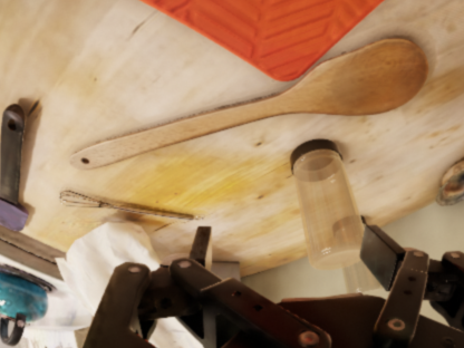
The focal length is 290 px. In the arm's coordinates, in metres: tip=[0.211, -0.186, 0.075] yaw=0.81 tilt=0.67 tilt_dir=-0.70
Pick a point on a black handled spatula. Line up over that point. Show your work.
Black handled spatula: at (7, 196)
Where the gripper would land: (267, 117)
Error right in the picture ~ -0.319 m
Error up in the picture ~ -0.110 m
Picture right, in the arm's axes = (cos(yaw), sin(yaw)) = (cos(0.81), sin(0.81)) = (0.689, 0.724)
Picture up, in the arm's axes = (-sin(yaw), cos(yaw)) = (-0.724, 0.689)
Move = error right * picture right + error up * picture up = -0.319 * (0.689, 0.724) + (-0.110) * (-0.724, 0.689) = (-0.140, -0.307) m
Target = tip + move = (0.211, -0.186) + (-0.140, -0.307) = (0.071, -0.493) m
Length of the move = sqrt((-0.140)**2 + (-0.307)**2) = 0.337 m
Lined up to begin with (within 0.02 m)? 0.337 >= 0.02, so no
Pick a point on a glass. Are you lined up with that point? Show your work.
Glass: at (316, 174)
Where the gripper would land: (267, 117)
Error right in the picture ~ 0.039 m
Error up in the picture ~ -0.028 m
Picture right, in the arm's axes = (cos(yaw), sin(yaw)) = (cos(0.81), sin(0.81)) = (0.689, 0.724)
Picture up, in the arm's axes = (-sin(yaw), cos(yaw)) = (-0.724, 0.689)
Move = error right * picture right + error up * picture up = 0.039 * (0.689, 0.724) + (-0.028) * (-0.724, 0.689) = (0.047, 0.009) m
Target = tip + move = (0.211, -0.186) + (0.047, 0.009) = (0.258, -0.177) m
Length of the move = sqrt(0.047**2 + 0.009**2) = 0.048 m
Lined up (within 0.02 m)? 0.048 >= 0.02, so no
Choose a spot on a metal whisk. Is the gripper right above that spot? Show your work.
Metal whisk: at (142, 211)
Where the gripper would land: (267, 117)
Error right in the picture ~ -0.130 m
Error up in the picture ~ -0.132 m
Picture right, in the arm's axes = (cos(yaw), sin(yaw)) = (cos(0.81), sin(0.81)) = (0.689, 0.724)
Picture up, in the arm's axes = (-sin(yaw), cos(yaw)) = (-0.724, 0.689)
Move = error right * picture right + error up * picture up = -0.130 * (0.689, 0.724) + (-0.132) * (-0.724, 0.689) = (0.006, -0.185) m
Target = tip + move = (0.211, -0.186) + (0.006, -0.185) = (0.217, -0.371) m
Length of the move = sqrt(0.006**2 + (-0.185)**2) = 0.185 m
Lined up (within 0.02 m)? 0.185 >= 0.02, so no
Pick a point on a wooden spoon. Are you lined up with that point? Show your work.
Wooden spoon: at (403, 61)
Where the gripper would land: (267, 117)
Error right in the picture ~ 0.096 m
Error up in the picture ~ 0.065 m
Picture right, in the arm's axes = (cos(yaw), sin(yaw)) = (cos(0.81), sin(0.81)) = (0.689, 0.724)
Picture up, in the arm's axes = (-sin(yaw), cos(yaw)) = (-0.724, 0.689)
Move = error right * picture right + error up * picture up = 0.096 * (0.689, 0.724) + 0.065 * (-0.724, 0.689) = (0.019, 0.114) m
Target = tip + move = (0.211, -0.186) + (0.019, 0.114) = (0.230, -0.072) m
Length of the move = sqrt(0.019**2 + 0.114**2) = 0.116 m
Lined up (within 0.02 m)? 0.116 >= 0.02, so no
